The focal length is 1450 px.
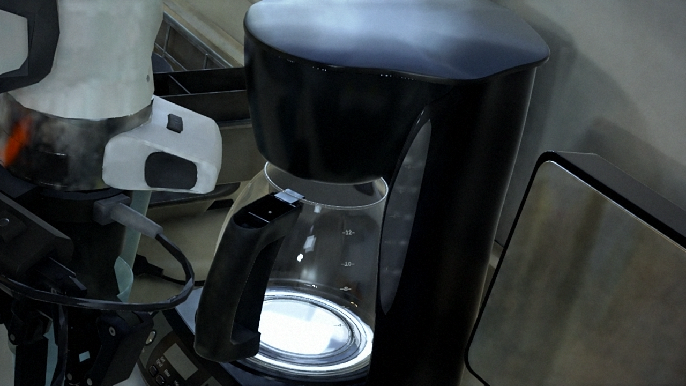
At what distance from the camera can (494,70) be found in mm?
1011

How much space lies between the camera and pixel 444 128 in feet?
3.350

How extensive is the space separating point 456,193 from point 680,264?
0.222m

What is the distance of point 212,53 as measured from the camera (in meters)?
1.493

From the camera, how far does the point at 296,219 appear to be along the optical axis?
3.484ft

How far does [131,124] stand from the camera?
823 millimetres

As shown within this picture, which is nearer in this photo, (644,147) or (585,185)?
(585,185)

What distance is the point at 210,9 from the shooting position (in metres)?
1.635

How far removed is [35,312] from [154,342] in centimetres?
23.9

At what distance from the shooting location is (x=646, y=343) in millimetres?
893

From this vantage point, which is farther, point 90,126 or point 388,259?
point 388,259

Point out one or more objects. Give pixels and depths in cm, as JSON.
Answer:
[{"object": "black power cord", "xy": [140, 265], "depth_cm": 128.8}]

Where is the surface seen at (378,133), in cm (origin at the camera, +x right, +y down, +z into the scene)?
(2.5, -4.2, 102.4)

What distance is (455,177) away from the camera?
104.5 cm

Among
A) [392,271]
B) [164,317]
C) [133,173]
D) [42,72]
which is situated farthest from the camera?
[164,317]

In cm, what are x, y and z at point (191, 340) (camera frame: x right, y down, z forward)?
(-11.8, 11.5, 112.9)

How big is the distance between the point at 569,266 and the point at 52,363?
0.365 m

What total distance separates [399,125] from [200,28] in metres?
0.659
